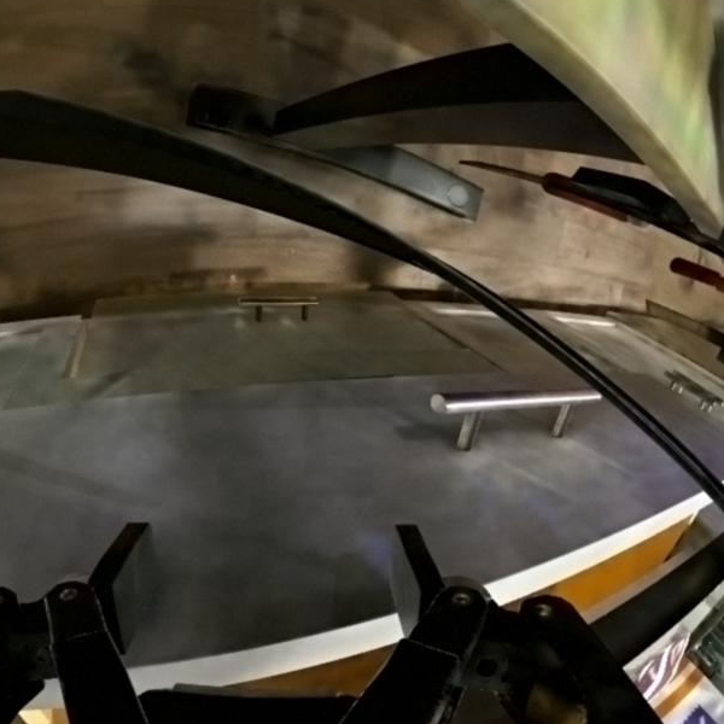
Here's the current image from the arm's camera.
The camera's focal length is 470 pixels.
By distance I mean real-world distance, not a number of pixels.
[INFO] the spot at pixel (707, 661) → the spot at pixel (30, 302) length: 172.1 centimeters.
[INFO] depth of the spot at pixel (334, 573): 14.3 centimeters.
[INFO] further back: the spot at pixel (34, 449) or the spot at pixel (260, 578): The spot at pixel (34, 449).
